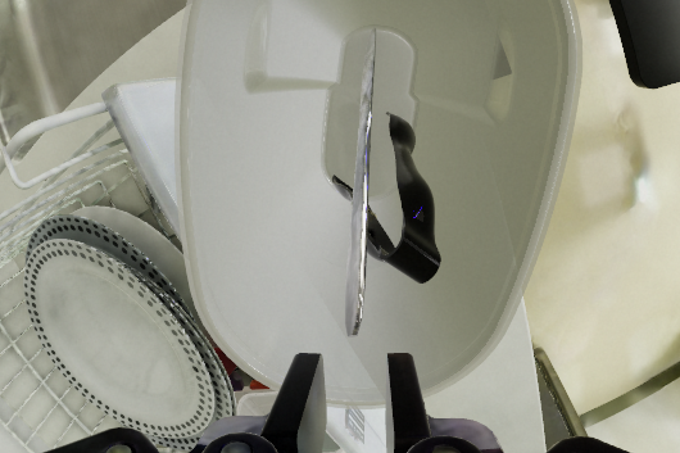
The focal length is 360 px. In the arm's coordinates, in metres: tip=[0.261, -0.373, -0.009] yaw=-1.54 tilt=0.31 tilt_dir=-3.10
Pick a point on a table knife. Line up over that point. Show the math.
Table knife: at (358, 264)
Spot straight below the gripper: (362, 257)
Gap right in the picture ~ -0.002 m
Gap up in the picture ~ -0.003 m
Picture right, in the arm's axes = (cos(yaw), sin(yaw)) = (cos(-1.54), sin(-1.54)) = (0.031, -1.000)
Picture up, in the arm's axes = (-sin(yaw), cos(yaw)) = (1.000, 0.031)
Move = gap right * picture right + gap up * picture up = -0.002 * (0.031, -1.000) + (-0.003) * (1.000, 0.031) = (-0.003, 0.002) m
Target = tip + move = (0.261, -0.373) + (-0.003, 0.002) = (0.258, -0.371) m
Length of the move = sqrt((-0.003)**2 + 0.002**2) = 0.004 m
Lined up before the move (within 0.02 m)? 0.004 < 0.02, so yes
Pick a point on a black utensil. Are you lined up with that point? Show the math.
Black utensil: at (417, 248)
Spot straight below the gripper: (362, 257)
Gap right in the picture ~ 0.022 m
Gap up in the picture ~ 0.007 m
Picture right, in the arm's axes = (cos(yaw), sin(yaw)) = (cos(-1.54), sin(-1.54)) = (0.031, -1.000)
Picture up, in the arm's axes = (-sin(yaw), cos(yaw)) = (1.000, 0.031)
Move = gap right * picture right + gap up * picture up = 0.022 * (0.031, -1.000) + 0.007 * (1.000, 0.031) = (0.008, -0.022) m
Target = tip + move = (0.261, -0.373) + (0.008, -0.022) = (0.269, -0.395) m
Length of the move = sqrt(0.008**2 + (-0.022)**2) = 0.023 m
Lined up (within 0.02 m)? 0.023 >= 0.02, so no
